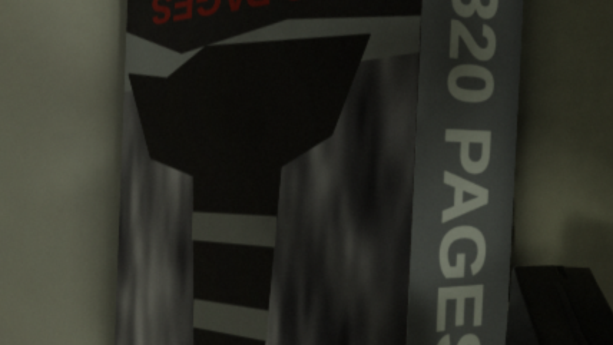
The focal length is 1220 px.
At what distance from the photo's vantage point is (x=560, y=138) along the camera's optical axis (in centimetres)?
22.3

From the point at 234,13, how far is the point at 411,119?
60 mm

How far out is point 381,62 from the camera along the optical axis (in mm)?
221

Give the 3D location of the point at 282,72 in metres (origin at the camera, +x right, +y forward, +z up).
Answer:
(-0.005, 0.244, 0.020)

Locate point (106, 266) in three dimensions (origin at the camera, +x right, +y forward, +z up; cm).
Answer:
(-4.9, 29.7, -2.3)

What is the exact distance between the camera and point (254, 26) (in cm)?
25.2

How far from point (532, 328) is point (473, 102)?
0.263 feet

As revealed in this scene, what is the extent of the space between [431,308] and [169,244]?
0.258 ft

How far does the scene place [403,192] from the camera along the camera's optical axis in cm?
21.5

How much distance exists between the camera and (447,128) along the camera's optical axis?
0.219 metres

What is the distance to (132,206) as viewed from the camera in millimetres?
288

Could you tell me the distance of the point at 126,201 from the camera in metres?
0.290

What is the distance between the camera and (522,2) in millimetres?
231

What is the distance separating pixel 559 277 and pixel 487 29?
0.244 ft

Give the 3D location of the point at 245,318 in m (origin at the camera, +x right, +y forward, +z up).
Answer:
(-0.013, 0.251, -0.030)

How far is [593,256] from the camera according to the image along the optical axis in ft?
0.708
